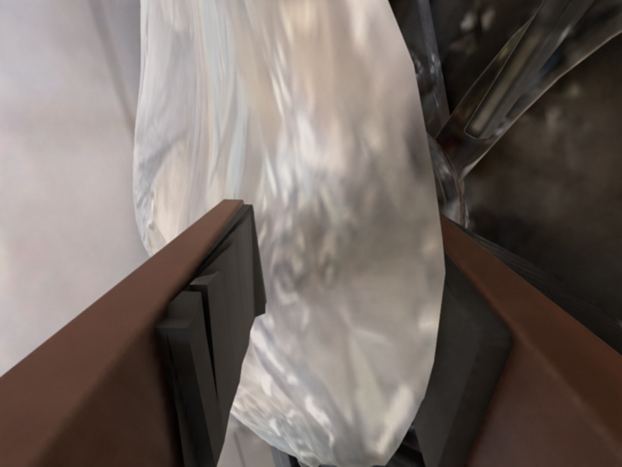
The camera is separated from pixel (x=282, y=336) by 2.9 inches.
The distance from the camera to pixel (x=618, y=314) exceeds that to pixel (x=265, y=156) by 5.1 inches.
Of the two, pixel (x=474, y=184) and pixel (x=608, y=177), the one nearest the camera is pixel (x=608, y=177).
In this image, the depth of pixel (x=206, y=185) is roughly 4.4 inches.
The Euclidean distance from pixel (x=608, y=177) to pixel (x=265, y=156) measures 8.9 inches.
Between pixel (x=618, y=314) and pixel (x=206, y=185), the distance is 10.4 inches.
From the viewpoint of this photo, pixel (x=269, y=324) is 3.1 inches away.
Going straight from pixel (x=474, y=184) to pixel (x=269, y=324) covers 8.8 inches.
